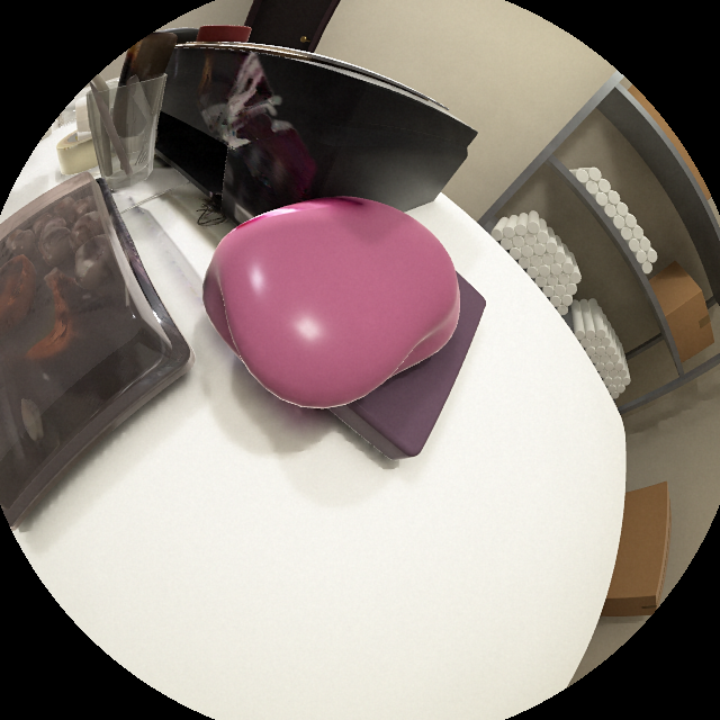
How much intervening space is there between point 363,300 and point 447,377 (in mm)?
99

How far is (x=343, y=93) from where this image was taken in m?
0.093

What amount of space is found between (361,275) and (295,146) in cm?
9.8

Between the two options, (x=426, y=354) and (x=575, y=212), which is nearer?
(x=426, y=354)

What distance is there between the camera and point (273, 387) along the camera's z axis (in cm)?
9.6

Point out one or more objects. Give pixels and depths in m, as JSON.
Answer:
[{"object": "clear cup", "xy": [133, 170], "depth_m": 0.156}, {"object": "rectangular food tray", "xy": [107, 196], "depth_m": 0.131}]

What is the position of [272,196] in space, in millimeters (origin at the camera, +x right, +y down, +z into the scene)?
(-63, -117, 160)

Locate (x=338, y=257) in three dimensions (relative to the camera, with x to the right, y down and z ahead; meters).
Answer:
(-0.011, -0.050, 0.123)

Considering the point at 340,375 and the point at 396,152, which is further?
the point at 396,152

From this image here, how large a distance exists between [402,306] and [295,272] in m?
0.055

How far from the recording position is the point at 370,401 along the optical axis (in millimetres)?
153

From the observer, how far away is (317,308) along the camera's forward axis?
0.345ft

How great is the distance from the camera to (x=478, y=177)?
1087 millimetres

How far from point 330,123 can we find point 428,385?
17.7cm

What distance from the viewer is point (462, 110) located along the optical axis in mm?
868

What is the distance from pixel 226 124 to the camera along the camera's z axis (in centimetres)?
13.1

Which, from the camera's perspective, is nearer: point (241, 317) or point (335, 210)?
point (241, 317)

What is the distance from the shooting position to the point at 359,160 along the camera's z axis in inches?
5.84
